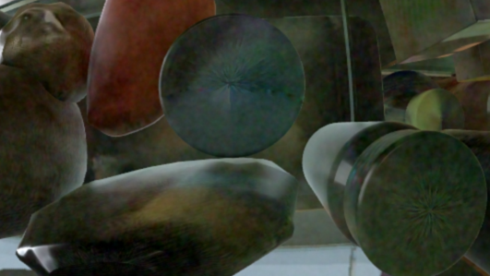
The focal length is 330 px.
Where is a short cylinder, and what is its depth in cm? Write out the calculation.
Position in the image: (224, 81)
Edge pixels: (158, 85), (305, 85)
Apparent size = 305 - 158 = 147 px
Actual size ~ 4.7 cm
Depth = focal length * actual size / apparent size = 330 * 4.7 / 147 = 10.6 cm
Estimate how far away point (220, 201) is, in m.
0.078
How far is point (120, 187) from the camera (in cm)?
10.0
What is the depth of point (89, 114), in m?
0.161
